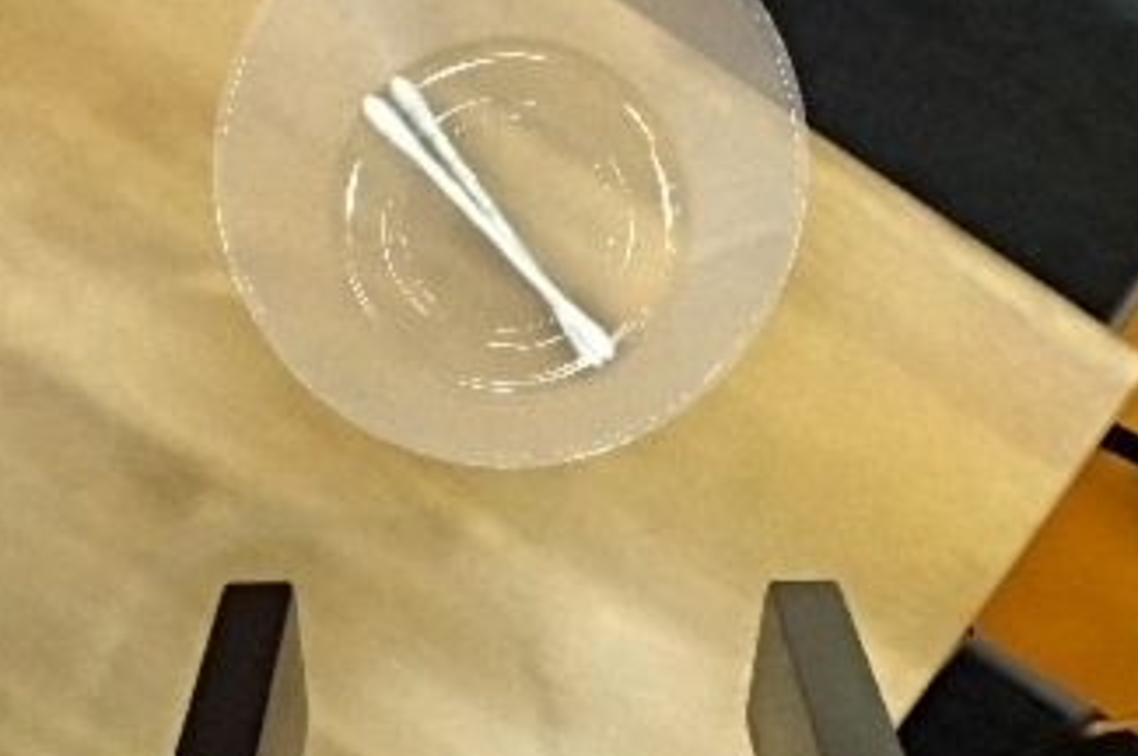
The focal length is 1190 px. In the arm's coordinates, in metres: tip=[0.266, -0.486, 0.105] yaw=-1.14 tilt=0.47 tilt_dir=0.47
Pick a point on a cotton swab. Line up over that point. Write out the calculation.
Cotton swab: at (600, 344)
Going straight down, the gripper lands at: (515, 476)
Gap right in the image: about 0.017 m
Gap up in the image: about 0.031 m
Image right, in the arm's axes = (cos(yaw), sin(yaw)) = (cos(-1.14), sin(-1.14)) = (0.418, -0.909)
Image up, in the arm's axes = (-sin(yaw), cos(yaw)) = (0.909, 0.418)
Move = gap right * image right + gap up * image up = 0.017 * (0.418, -0.909) + 0.031 * (0.909, 0.418) = (0.035, -0.002) m
New position = tip + move = (0.266, -0.486) + (0.035, -0.002) = (0.301, -0.488) m
Distance to move = sqrt(0.035^2 + (-0.002)^2) = 0.035 m
Lined up before the move (within 0.02 m)? 0.035 >= 0.02, so no
